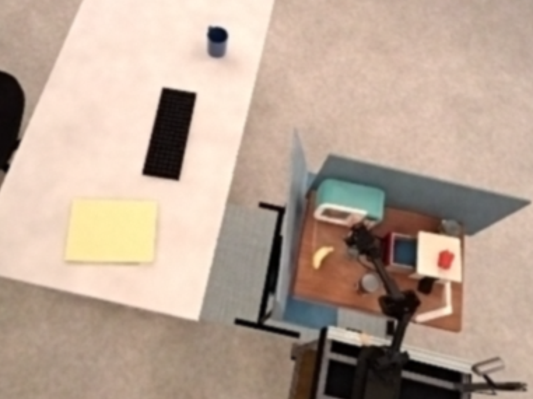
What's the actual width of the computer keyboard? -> 13cm
